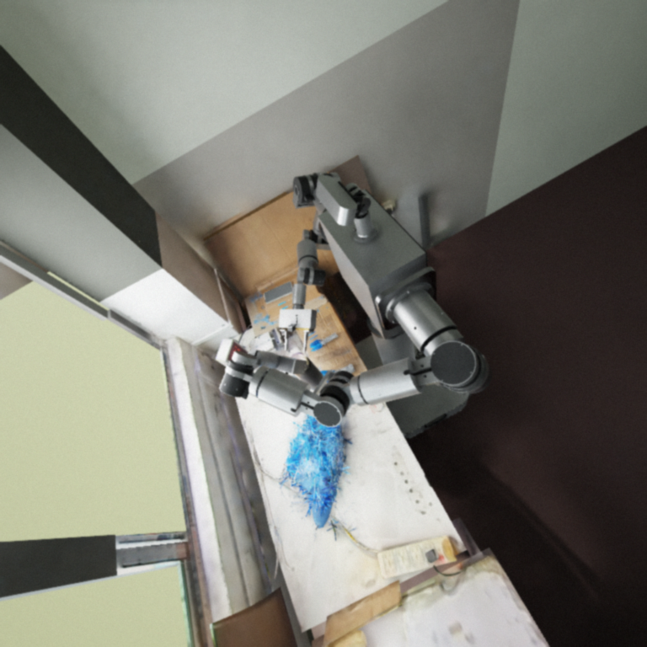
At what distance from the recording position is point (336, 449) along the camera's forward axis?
1181 mm

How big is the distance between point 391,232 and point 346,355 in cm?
72.7

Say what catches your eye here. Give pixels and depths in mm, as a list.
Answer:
- beige power strip (419, 558): 1020 mm

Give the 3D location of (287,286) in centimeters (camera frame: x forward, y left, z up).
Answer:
(175.1, 19.3, 19.7)

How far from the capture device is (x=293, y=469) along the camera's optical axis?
3.919 ft

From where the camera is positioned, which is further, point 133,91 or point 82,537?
point 133,91

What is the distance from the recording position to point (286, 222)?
169.9cm

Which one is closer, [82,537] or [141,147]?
[82,537]

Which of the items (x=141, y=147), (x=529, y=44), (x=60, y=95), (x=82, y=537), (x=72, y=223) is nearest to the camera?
(x=82, y=537)

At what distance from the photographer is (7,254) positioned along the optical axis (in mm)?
980

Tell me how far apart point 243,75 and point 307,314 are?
0.954 metres

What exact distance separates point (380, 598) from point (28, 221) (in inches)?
61.74

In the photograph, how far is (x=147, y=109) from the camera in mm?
1208

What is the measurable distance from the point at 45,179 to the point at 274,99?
89.8 cm

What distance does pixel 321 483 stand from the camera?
3.760 feet

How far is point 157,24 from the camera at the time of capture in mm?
1059

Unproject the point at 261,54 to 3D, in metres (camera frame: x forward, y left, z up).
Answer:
(1.227, 0.234, 1.015)

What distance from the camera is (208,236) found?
1679 millimetres
